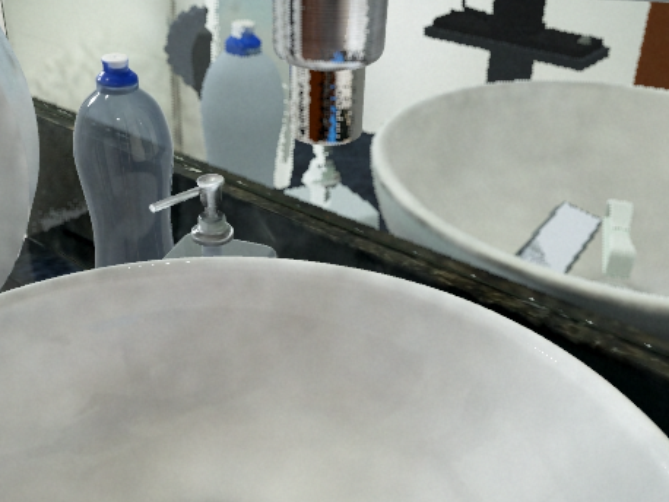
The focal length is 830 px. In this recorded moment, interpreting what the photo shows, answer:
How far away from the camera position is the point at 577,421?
0.413 metres

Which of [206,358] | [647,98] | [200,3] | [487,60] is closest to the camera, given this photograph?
[647,98]

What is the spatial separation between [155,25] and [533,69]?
289 mm

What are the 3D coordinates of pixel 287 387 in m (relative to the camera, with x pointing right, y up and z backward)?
(-0.028, -0.081, -0.499)

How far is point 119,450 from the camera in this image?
1.561 feet

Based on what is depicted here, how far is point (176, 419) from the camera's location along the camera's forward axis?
490mm

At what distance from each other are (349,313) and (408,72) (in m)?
0.143

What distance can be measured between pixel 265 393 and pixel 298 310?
54 mm

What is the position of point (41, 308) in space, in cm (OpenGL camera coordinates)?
(-16.3, -3.2, -46.4)

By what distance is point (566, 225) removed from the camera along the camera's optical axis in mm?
443

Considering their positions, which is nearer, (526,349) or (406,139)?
(526,349)

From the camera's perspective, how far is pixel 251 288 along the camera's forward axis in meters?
0.497

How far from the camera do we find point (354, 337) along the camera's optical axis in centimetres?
49.3

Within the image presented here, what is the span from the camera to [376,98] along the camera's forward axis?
1.605 feet

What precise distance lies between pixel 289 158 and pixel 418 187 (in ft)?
0.331

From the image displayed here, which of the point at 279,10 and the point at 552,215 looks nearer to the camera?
the point at 279,10

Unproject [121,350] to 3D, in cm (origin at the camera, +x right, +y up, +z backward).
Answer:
(-12.4, -5.8, -48.9)

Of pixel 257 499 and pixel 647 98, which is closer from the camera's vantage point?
pixel 647 98

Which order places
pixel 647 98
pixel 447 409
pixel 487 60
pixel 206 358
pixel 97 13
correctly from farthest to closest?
pixel 97 13 → pixel 206 358 → pixel 447 409 → pixel 487 60 → pixel 647 98

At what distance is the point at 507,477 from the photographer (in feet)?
1.437

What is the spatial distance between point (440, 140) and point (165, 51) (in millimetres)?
229

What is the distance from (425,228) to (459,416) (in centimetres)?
11.3

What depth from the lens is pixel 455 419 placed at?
46.5 cm
